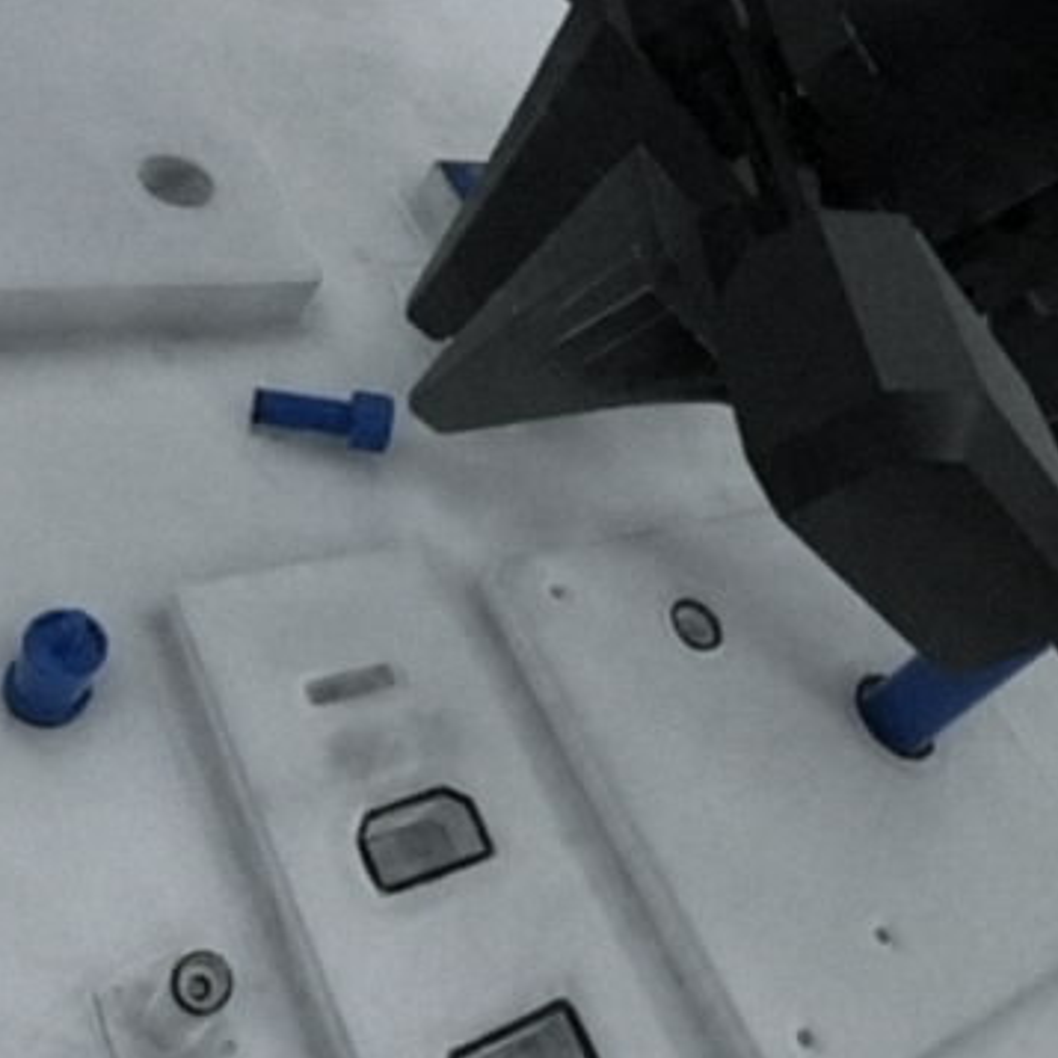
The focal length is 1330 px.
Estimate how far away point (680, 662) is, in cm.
26.8
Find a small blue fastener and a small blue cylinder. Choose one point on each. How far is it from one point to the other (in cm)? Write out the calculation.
Small blue fastener: at (371, 434), depth ≈ 27.0 cm
Small blue cylinder: at (75, 641), depth ≈ 20.1 cm
Offset across the image ≈ 4.6 cm
Depth offset = 27.0 - 20.1 = 6.9 cm
Straight-line distance = √(offset across the image² + depth offset²) = √(4.6² + 6.9²) = 8.3 cm
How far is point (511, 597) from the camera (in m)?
0.261
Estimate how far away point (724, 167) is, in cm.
26.0
